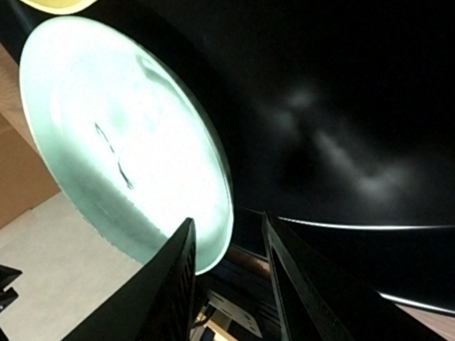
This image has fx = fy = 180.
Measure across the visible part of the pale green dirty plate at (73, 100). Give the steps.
Actual span ~ 17.4 cm
Edge pixels: (42, 22), (215, 264)
Apparent span = sqrt((215 - 42)**2 + (264 - 22)**2) = 297 px
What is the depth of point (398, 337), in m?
0.032
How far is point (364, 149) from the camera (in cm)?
7.0
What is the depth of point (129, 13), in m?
0.091
